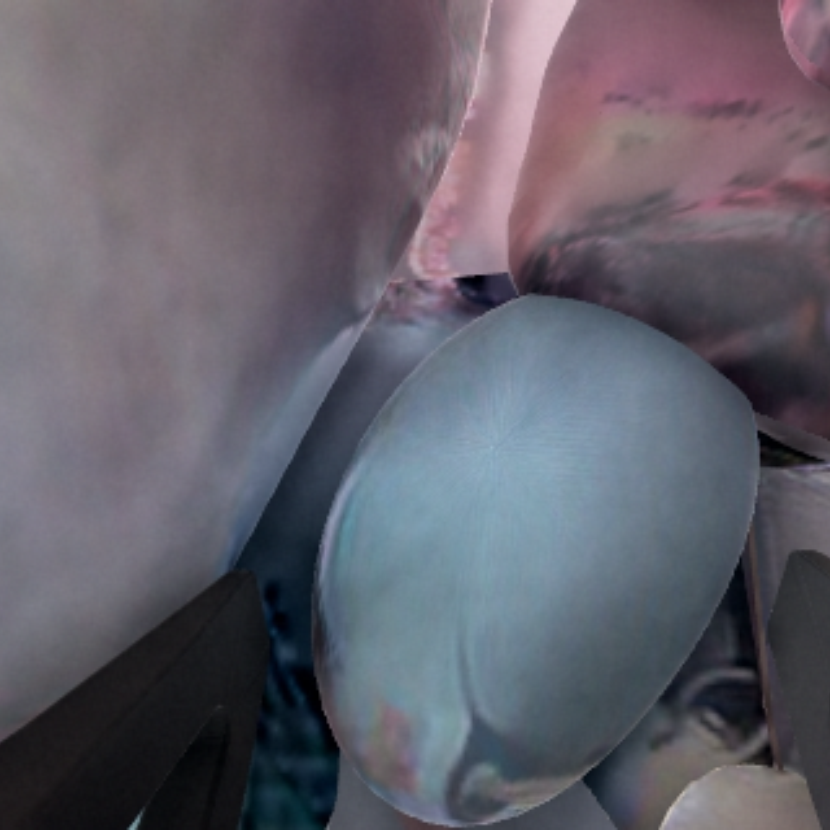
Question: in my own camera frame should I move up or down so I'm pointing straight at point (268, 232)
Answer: up

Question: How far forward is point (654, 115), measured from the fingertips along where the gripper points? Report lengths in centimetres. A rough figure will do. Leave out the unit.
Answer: 3

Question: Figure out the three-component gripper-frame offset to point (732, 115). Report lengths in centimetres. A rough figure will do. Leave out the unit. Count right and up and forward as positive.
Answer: (2, 5, 2)

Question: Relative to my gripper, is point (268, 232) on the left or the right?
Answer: left

